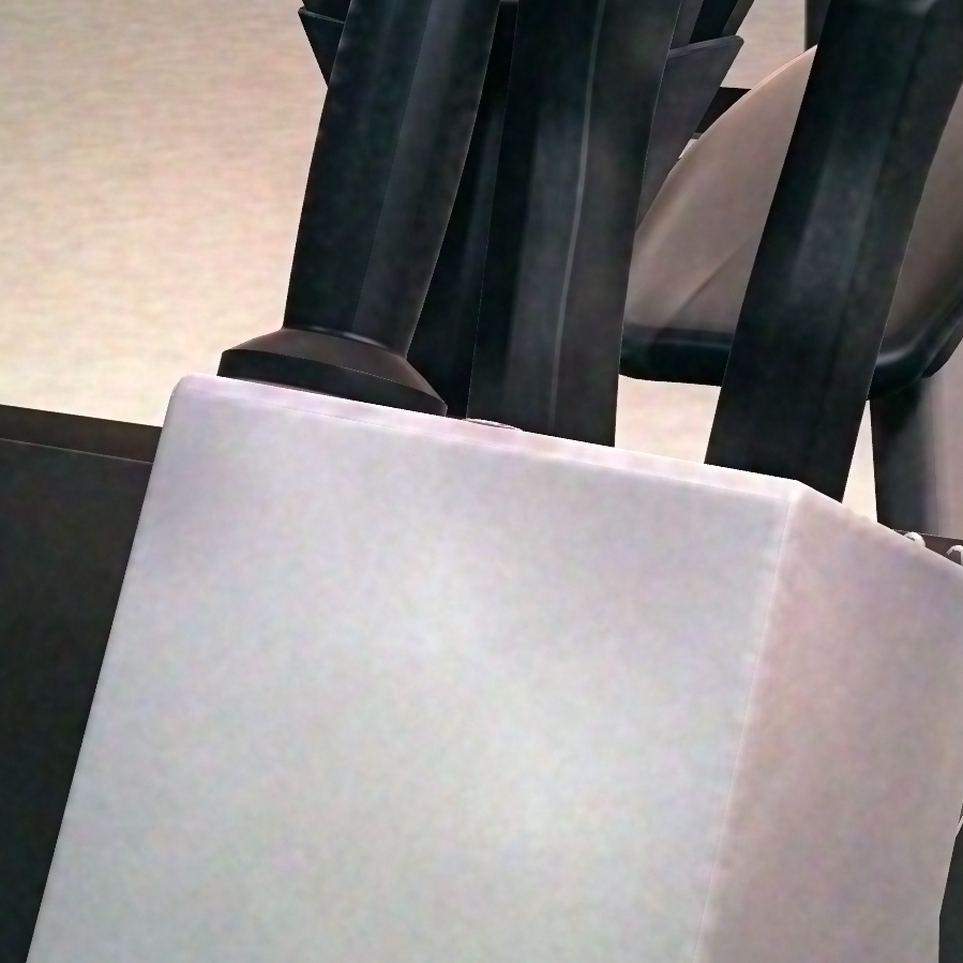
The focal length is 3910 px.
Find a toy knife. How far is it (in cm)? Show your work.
Position in the image: (814, 406)
Edge pixels: (769, 211), (906, 251)
Apparent size = √((906 − 769)² + (251 − 211)²) = 143 px
Physical size ≈ 1.4 cm
Distance from the camera = focal length × physical size / apparent size = 3910 × 1.4 / 143 = 38.3 cm
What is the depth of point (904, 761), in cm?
39.6
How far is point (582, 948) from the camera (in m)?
0.360
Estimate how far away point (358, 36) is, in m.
0.397
